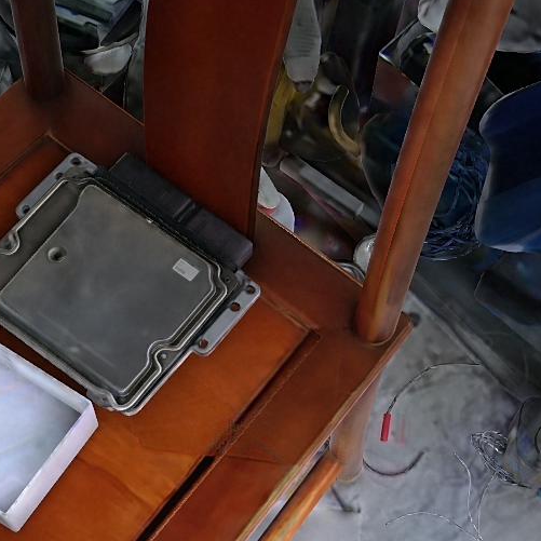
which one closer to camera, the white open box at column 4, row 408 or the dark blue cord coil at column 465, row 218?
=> The white open box.
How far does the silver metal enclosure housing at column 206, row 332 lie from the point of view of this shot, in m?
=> 0.972 meters.
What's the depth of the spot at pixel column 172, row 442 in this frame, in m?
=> 0.963 meters.
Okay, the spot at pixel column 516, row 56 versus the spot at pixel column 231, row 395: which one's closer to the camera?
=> The spot at pixel column 231, row 395.
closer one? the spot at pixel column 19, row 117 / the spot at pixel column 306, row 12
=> The spot at pixel column 19, row 117.
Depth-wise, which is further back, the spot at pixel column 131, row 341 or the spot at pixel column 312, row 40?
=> The spot at pixel column 312, row 40.
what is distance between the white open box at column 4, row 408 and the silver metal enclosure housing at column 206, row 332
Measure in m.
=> 0.170 meters.
